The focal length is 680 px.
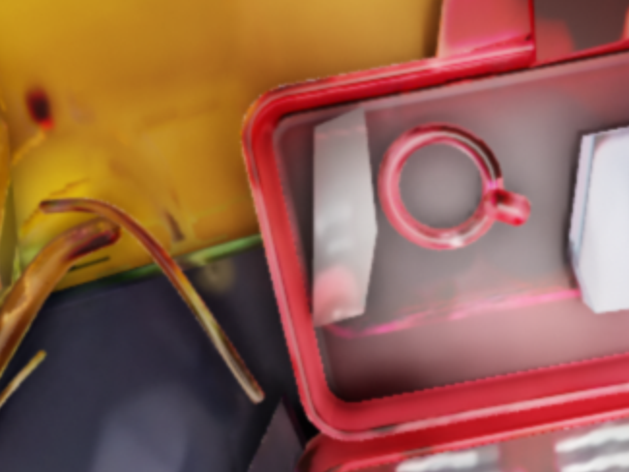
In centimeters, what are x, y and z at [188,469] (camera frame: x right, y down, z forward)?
(-3.8, 7.3, 21.0)

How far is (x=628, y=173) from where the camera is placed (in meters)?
0.17

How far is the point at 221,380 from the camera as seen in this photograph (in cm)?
20.7

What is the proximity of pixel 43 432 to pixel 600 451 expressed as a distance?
169 millimetres

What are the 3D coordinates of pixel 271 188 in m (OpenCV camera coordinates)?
(-0.010, -0.012, 0.193)

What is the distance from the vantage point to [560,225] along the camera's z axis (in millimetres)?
189

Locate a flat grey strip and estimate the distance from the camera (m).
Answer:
(347,175), 0.189 m

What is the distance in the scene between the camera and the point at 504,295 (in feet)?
0.63

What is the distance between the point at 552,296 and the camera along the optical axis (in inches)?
7.51

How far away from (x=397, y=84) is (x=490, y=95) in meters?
0.03

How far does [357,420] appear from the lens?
19.0 cm

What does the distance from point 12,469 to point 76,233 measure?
80 millimetres

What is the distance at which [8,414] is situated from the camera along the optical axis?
214mm

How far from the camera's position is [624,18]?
0.17m
